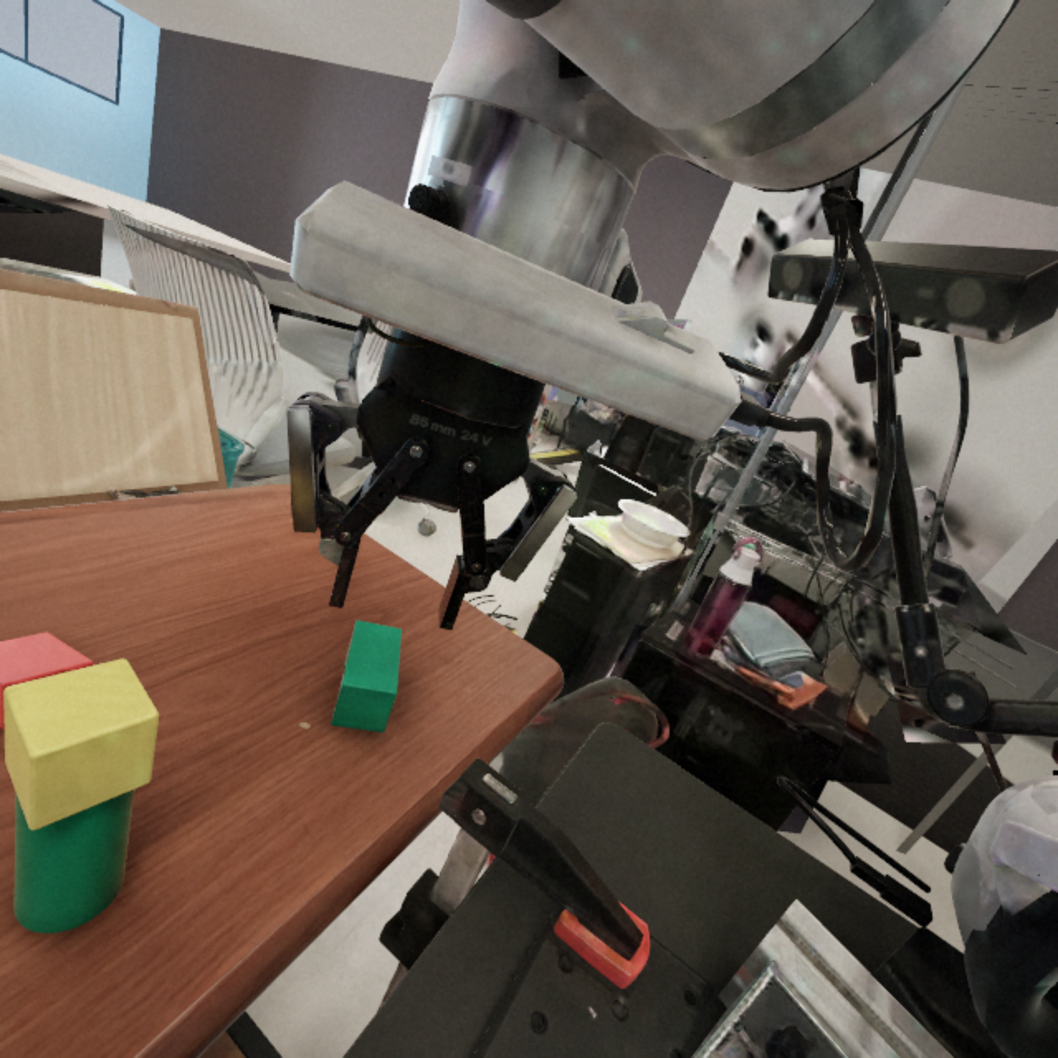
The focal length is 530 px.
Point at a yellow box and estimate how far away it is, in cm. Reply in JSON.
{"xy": [50, 766], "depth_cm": 14.2}
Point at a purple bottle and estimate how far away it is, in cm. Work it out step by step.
Location: (743, 571)
Opposite edges: (694, 652), (756, 539)
Size in pixels = sqrt((756 - 694)^2 + (652 - 539)^2) = 129 px
True size ≈ 28.2 cm
Distance = focal length * true size / size in pixels = 530 * 28.2 / 129 = 115.9 cm
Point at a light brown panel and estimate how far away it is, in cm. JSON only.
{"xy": [81, 290], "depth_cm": 42.6}
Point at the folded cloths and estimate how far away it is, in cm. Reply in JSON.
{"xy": [754, 637], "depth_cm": 122.0}
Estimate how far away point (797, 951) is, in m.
0.22
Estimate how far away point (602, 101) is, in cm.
17.3
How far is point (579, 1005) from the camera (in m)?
0.21
